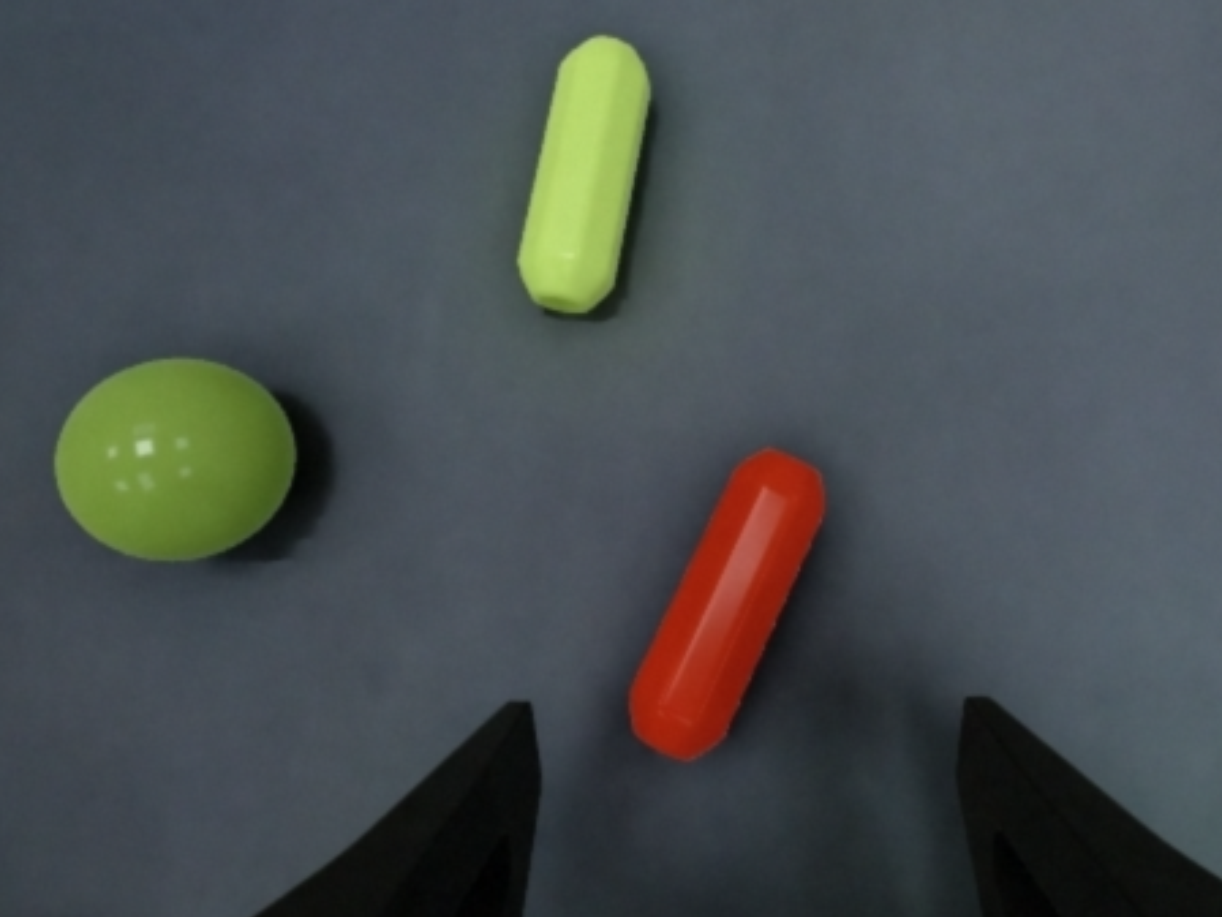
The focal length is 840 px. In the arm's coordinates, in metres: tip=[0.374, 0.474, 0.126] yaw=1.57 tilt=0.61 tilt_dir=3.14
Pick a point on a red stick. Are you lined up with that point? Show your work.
Red stick: at (738, 551)
Going straight down, the gripper lands at: (742, 683)
Error right in the image ≈ 0.000 m
Error up in the image ≈ 0.024 m
Image right, in the arm's axes = (cos(yaw), sin(yaw)) = (cos(1.57), sin(1.57)) = (0.001, 1.000)
Image up, in the arm's axes = (-sin(yaw), cos(yaw)) = (-1.000, 0.001)
Move = error right * image right + error up * image up = 0.000 * (0.001, 1.000) + 0.024 * (-1.000, 0.001) = (-0.024, 0.000) m
Target = tip + move = (0.374, 0.474) + (-0.024, 0.000) = (0.350, 0.474) m
Distance to move = sqrt((-0.024)^2 + 0.000^2) = 0.024 m
Lined up (within 0.02 m)? 0.024 >= 0.02, so no
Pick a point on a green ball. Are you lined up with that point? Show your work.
Green ball: at (221, 482)
Going straight down, the gripper lands at: (742, 683)
Error right in the image ≈ -0.084 m
Error up in the image ≈ 0.035 m
Image right, in the arm's axes = (cos(yaw), sin(yaw)) = (cos(1.57), sin(1.57)) = (0.001, 1.000)
Image up, in the arm's axes = (-sin(yaw), cos(yaw)) = (-1.000, 0.001)
Move = error right * image right + error up * image up = -0.084 * (0.001, 1.000) + 0.035 * (-1.000, 0.001) = (-0.035, -0.084) m
Target = tip + move = (0.374, 0.474) + (-0.035, -0.084) = (0.339, 0.390) m
Distance to move = sqrt((-0.035)^2 + (-0.084)^2) = 0.091 m
Lined up (within 0.02 m)? 0.091 >= 0.02, so no
